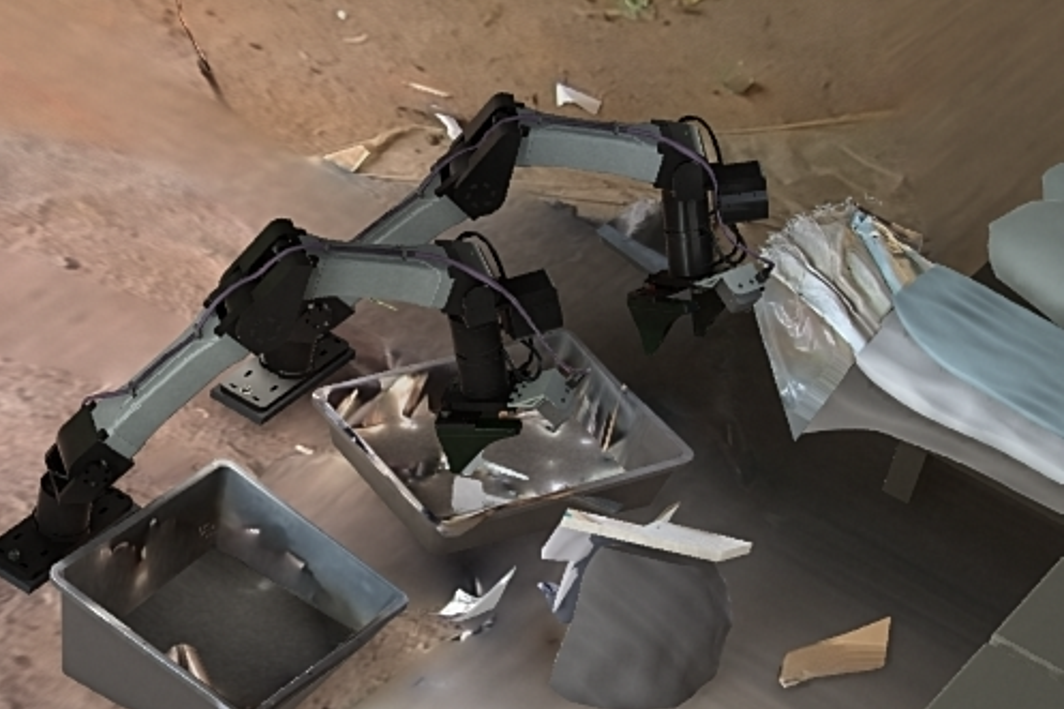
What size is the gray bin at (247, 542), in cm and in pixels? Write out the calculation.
True span ~ 29.0 cm
Edges: (128, 517), (299, 703)
Apparent span = sqrt((299 - 128)**2 + (703 - 517)**2) = 253 px
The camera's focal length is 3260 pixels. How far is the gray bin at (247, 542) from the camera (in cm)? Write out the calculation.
Distance from the camera = focal length * true span / apparent span = 3260 * 29.0 / 253 = 373.7 cm
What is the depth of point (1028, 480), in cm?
402.6
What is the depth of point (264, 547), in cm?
383.3
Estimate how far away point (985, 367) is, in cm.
409.1
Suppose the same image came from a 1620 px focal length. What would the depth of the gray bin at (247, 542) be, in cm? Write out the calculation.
Distance from the camera = focal length * true span / apparent span = 1620 * 29.0 / 253 = 185.7 cm
